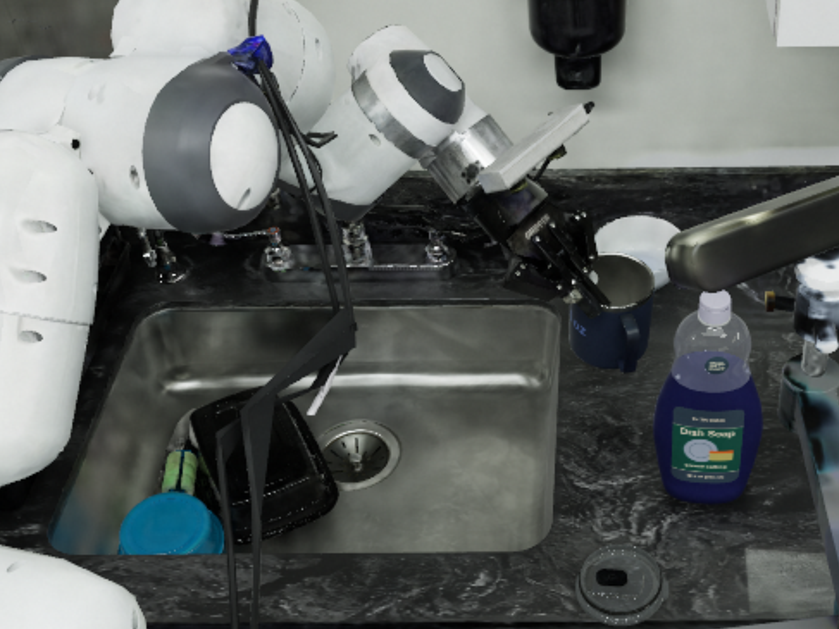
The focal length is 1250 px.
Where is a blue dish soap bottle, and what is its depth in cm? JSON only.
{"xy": [714, 454], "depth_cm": 126.2}
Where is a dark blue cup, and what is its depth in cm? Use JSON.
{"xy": [631, 328], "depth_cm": 130.1}
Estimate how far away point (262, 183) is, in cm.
80.9
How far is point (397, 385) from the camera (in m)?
1.651
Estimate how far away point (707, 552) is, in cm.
127.3
